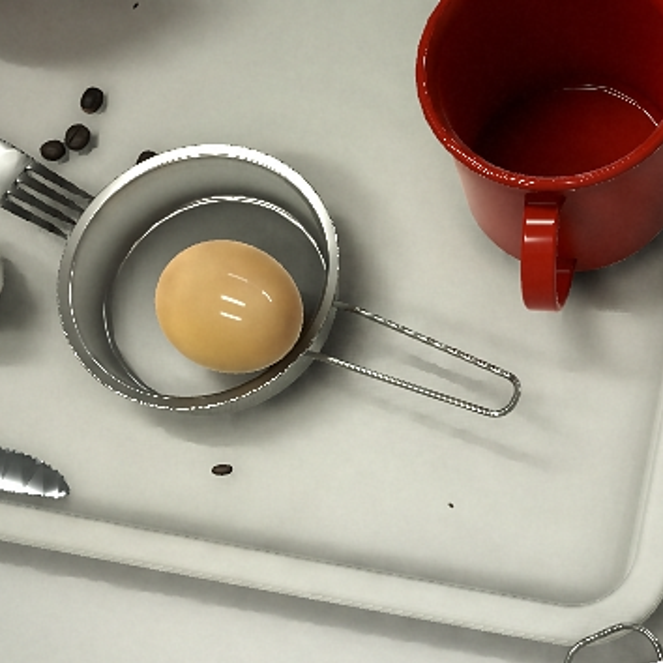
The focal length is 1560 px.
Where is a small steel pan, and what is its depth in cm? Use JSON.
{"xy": [178, 190], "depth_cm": 57.8}
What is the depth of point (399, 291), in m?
0.568
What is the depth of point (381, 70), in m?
0.598
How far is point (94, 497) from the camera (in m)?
0.553
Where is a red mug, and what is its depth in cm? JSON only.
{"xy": [590, 118], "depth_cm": 58.1}
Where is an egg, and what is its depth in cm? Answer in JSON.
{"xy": [221, 281], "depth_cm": 51.9}
